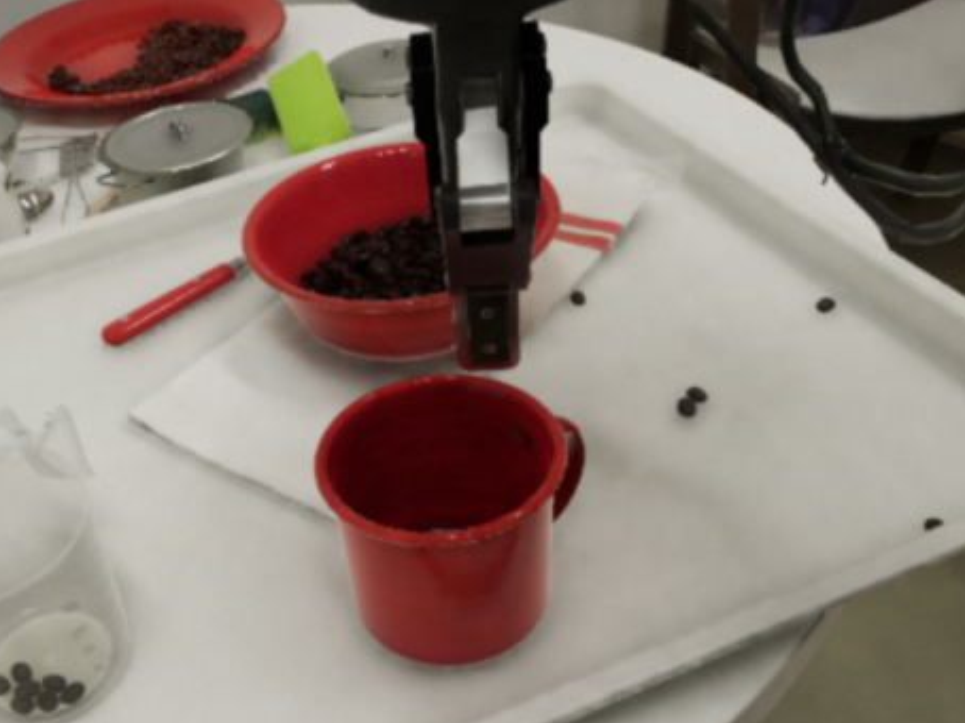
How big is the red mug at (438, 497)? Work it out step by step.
Actual size ≈ 11.1 cm
Endpoints: (397, 654), (472, 374)
Size in the image = √((472 - 397)² + (654 - 374)²) = 290 px
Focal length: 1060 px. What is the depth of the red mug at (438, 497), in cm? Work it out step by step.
Depth = focal length · actual size / size in the image = 1060 · 11.1 / 290 = 40.6 cm
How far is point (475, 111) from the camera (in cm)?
27.4
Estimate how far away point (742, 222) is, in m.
0.606
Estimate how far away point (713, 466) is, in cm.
47.1
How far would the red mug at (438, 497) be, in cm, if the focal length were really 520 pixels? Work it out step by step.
Depth = focal length · actual size / size in the image = 520 · 11.1 / 290 = 19.9 cm
